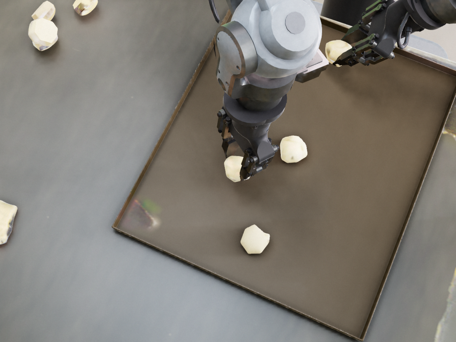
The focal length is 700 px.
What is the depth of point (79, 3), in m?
1.113
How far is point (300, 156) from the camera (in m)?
1.043
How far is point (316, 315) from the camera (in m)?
0.976
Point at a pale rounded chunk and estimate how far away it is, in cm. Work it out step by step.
Location: (289, 147)
Endpoints: (292, 135), (294, 162)
Size in the image = sqrt((294 - 292)**2 + (162 - 135)**2) = 27 px
Real size ~ 4.0 cm
Depth = focal length * real size / size in the image = 700 * 4.0 / 27 = 103.7 cm
